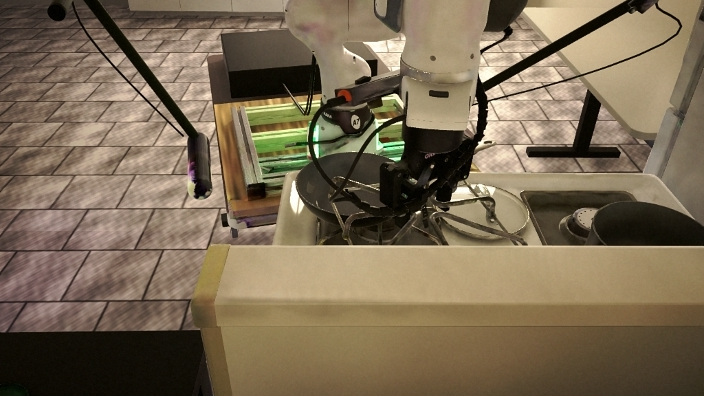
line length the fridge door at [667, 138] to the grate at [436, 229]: 73.2 centimeters
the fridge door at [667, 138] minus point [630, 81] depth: -81.9 centimeters
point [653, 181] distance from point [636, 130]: 62.1 centimeters
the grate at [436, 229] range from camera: 69.6 centimeters
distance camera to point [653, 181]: 111.5 centimeters
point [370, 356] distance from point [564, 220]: 66.2 centimeters
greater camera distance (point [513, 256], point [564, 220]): point [564, 220]
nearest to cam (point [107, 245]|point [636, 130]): point [636, 130]
